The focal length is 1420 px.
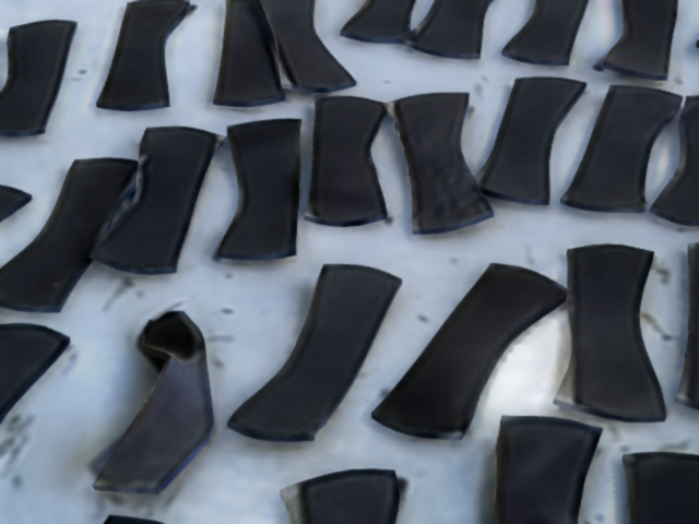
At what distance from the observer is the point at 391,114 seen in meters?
0.39

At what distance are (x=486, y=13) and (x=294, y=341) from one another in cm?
16.0

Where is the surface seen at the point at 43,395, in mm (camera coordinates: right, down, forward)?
(-67, 29, 313)

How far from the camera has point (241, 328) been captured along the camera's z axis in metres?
0.33

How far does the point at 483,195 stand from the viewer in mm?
359

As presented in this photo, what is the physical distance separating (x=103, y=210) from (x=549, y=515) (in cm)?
14.5

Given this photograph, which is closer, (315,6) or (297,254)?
(297,254)

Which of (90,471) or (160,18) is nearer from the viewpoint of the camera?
(90,471)

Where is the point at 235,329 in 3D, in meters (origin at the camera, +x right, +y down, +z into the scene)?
(-0.026, 0.015, 0.329)

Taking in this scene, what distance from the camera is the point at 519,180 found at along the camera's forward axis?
368 mm

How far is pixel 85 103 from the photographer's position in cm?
40.3

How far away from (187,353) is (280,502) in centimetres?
4.6

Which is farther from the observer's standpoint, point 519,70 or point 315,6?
point 315,6

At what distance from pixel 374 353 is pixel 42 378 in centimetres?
7.4

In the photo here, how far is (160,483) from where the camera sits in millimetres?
284

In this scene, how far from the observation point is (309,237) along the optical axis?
35.5 centimetres

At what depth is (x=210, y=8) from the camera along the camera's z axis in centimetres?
44.4
